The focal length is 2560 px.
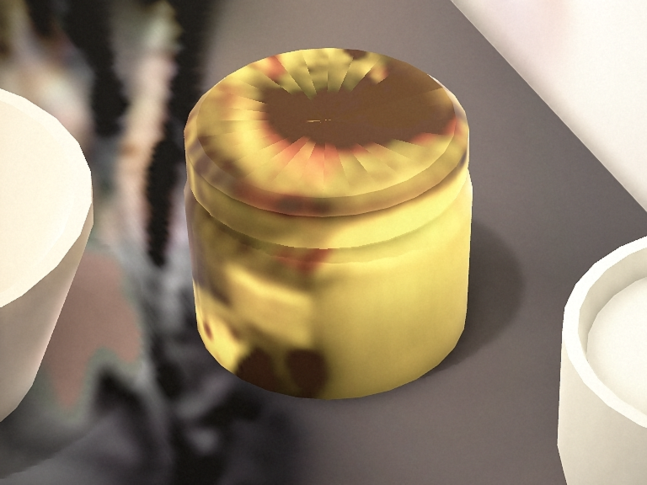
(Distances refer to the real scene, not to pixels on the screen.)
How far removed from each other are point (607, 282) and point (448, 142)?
74 millimetres

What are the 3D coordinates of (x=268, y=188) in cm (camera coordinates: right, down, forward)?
(-1.2, -1.2, 57.0)

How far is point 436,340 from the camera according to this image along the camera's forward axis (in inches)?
23.70

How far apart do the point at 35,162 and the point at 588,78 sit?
0.16 m

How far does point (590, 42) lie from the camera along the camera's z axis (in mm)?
679

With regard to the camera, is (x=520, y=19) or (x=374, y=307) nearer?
(x=374, y=307)

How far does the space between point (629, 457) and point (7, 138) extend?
0.641 ft

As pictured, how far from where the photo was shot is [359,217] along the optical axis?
1.860 feet

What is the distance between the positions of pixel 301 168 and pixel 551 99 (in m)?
0.16

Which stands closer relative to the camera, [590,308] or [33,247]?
[590,308]

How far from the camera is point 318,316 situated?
0.58 m

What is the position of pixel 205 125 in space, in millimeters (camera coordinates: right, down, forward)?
(-27, -27, 589)

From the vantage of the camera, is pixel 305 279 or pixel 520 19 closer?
pixel 305 279

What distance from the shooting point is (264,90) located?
60.0 cm

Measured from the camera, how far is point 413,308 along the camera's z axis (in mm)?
589

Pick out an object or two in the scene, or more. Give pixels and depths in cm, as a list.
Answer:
- yellow jar (345, 194): 56.7 cm

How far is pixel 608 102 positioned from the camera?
2.222 ft

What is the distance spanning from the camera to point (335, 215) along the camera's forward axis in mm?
566
